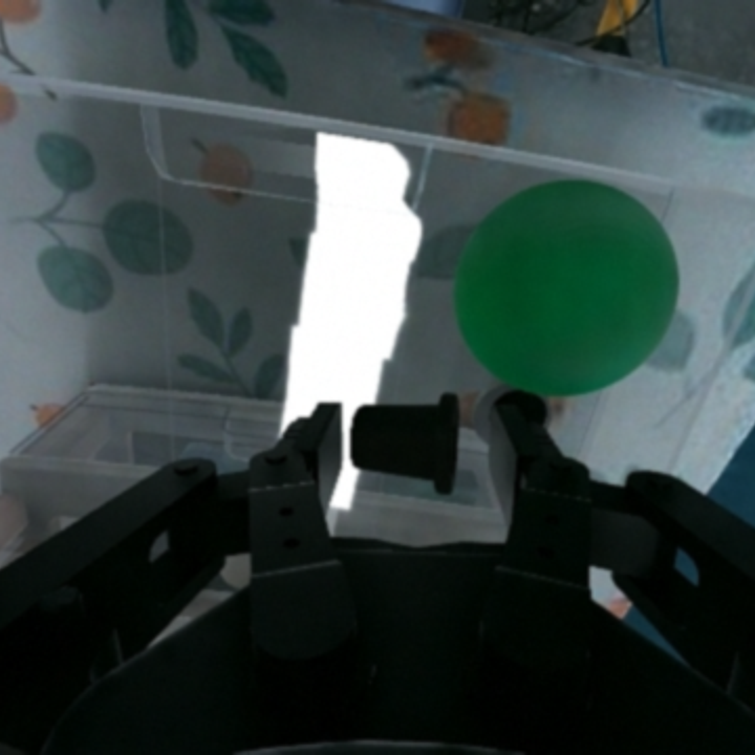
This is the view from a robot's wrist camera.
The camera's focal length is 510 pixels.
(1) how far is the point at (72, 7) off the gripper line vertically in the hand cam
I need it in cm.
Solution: It's 13.4 centimeters up.
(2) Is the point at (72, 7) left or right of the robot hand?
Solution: Looks like left.
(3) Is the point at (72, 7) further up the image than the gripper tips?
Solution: Yes.
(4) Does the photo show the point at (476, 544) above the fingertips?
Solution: No.
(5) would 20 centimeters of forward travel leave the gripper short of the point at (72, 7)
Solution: No.
